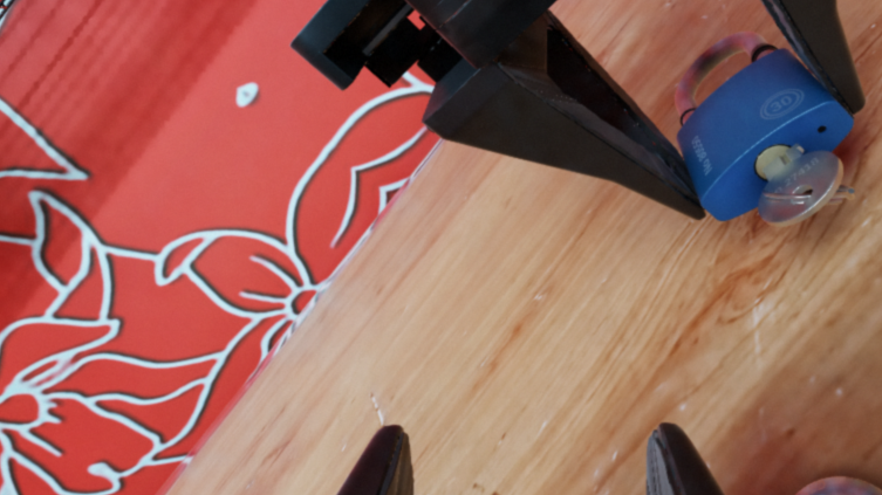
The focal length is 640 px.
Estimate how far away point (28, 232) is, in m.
0.464
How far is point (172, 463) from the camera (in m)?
0.542
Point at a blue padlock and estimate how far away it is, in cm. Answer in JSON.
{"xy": [794, 101], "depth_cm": 14.6}
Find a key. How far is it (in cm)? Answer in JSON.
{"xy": [785, 197], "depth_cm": 13.6}
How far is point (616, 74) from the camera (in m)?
0.330
